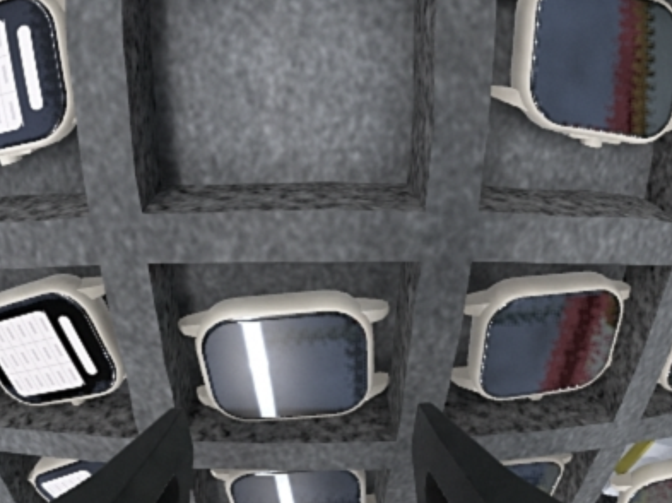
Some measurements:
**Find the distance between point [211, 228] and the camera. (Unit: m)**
That's 0.106 m.

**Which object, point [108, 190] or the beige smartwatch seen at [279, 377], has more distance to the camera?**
The beige smartwatch seen at [279, 377] is the farther one.

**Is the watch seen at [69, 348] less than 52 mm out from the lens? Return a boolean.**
False

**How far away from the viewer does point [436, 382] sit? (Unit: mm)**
Its depth is about 127 mm.

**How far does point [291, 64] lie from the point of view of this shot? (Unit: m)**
0.112 m or so.

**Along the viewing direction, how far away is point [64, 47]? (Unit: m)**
Close to 0.094 m.

